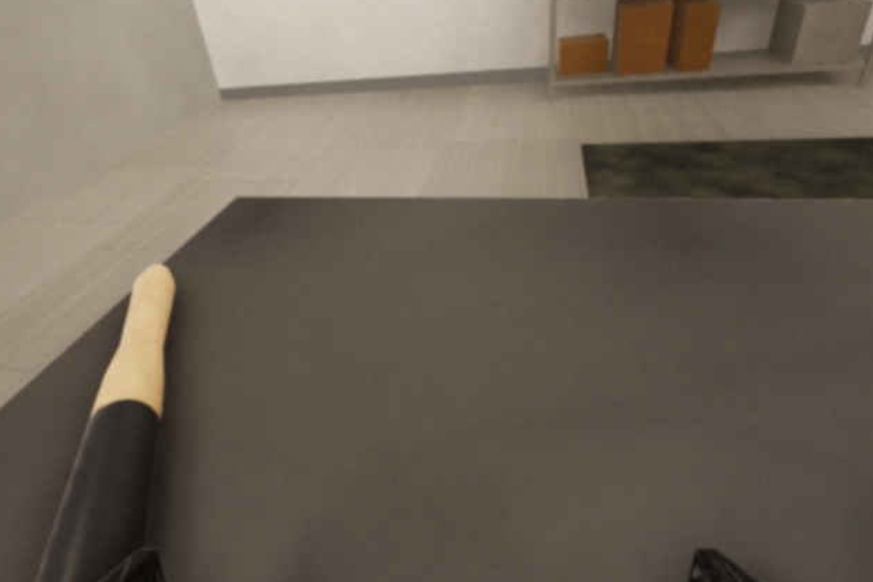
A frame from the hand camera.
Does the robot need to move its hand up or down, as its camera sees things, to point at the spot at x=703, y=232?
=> Up
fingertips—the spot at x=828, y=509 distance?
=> 9.5 cm
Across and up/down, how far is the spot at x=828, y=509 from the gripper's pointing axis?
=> Right 9.2 cm, down 1.1 cm
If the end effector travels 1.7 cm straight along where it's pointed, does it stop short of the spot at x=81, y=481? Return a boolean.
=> True
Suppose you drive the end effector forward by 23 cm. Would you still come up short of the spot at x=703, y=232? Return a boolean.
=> False
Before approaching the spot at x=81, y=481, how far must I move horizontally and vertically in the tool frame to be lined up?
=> Left 8.0 cm, down 1.1 cm
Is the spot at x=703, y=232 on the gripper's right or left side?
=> Right
